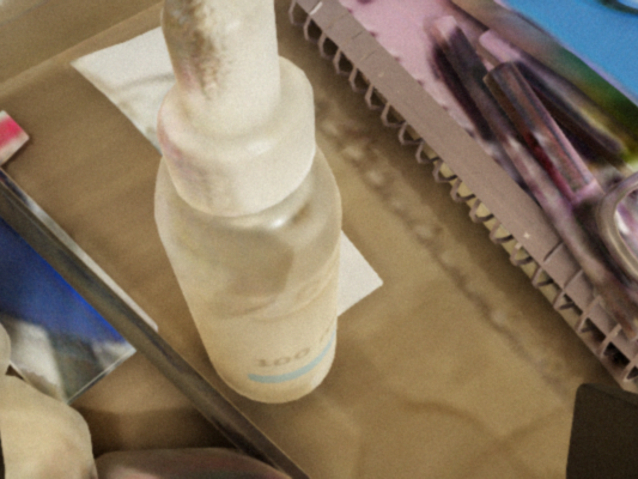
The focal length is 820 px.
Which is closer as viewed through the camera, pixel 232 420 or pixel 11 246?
pixel 232 420

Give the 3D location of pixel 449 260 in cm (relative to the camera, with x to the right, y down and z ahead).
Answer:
(4.2, 0.7, 26.5)

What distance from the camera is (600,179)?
0.831 ft

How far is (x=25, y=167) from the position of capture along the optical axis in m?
0.276

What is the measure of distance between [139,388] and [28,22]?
0.449m

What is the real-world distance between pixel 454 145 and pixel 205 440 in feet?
0.382

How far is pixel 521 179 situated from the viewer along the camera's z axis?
25.4 cm

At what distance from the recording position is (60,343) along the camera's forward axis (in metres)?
0.246

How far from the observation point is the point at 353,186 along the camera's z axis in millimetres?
276

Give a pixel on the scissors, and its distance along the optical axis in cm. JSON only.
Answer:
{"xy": [629, 183], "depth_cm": 23.0}

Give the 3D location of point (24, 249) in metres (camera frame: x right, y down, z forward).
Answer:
(-0.094, 0.003, 0.259)

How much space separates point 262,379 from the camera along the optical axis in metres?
0.218

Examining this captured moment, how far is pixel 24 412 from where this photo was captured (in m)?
0.212

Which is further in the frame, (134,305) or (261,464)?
(134,305)

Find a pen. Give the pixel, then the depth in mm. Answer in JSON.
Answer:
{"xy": [548, 153], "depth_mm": 242}

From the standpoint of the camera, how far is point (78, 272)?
24.6 cm

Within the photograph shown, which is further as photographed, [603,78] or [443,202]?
[443,202]

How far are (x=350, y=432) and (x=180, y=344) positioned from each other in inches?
2.28

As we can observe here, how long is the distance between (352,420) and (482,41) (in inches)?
5.04
